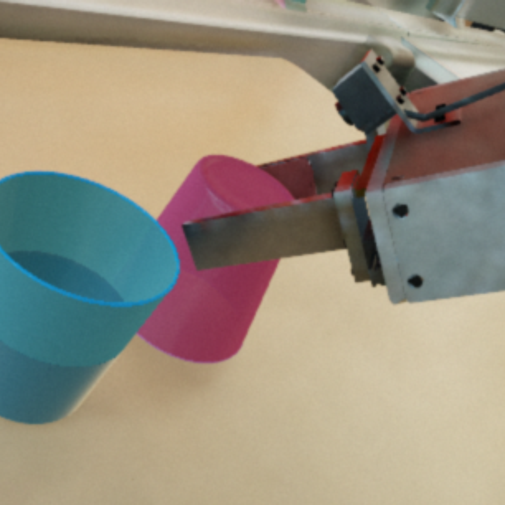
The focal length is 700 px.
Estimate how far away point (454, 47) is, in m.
1.274
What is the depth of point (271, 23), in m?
0.838
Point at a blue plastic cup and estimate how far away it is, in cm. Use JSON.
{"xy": [53, 345], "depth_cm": 25.0}
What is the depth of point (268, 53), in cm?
88.4
